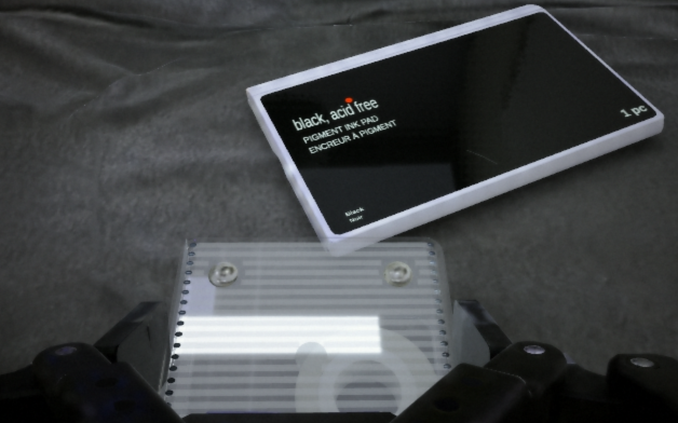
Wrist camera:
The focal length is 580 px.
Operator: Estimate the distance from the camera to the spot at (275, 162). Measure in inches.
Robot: 11.9 inches.
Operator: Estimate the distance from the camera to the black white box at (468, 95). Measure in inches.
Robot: 12.3 inches.
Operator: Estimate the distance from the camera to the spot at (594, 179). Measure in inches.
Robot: 11.8 inches.
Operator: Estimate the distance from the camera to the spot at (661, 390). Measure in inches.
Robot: 3.9 inches.
